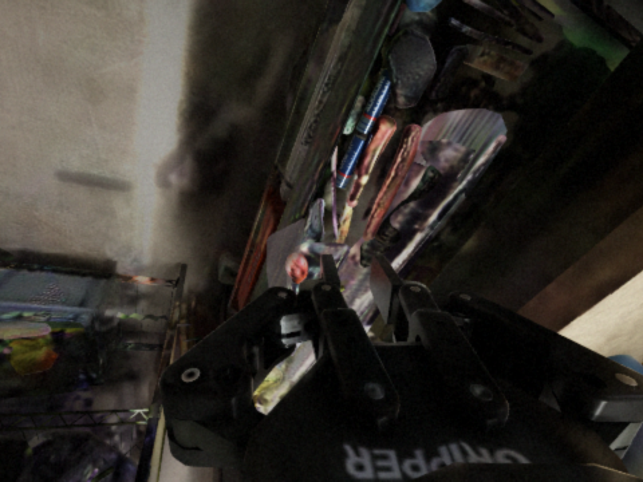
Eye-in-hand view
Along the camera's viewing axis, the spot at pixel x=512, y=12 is eight inches out.
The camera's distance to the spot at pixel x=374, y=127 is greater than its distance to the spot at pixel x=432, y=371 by six inches.
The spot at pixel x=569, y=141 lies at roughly seven inches from the camera.
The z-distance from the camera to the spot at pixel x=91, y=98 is thirty inches.
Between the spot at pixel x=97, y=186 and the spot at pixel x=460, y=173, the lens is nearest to the spot at pixel x=460, y=173.
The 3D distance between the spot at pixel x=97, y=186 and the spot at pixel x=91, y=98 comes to eleven inches.
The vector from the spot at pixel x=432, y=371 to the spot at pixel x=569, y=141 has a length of six inches.
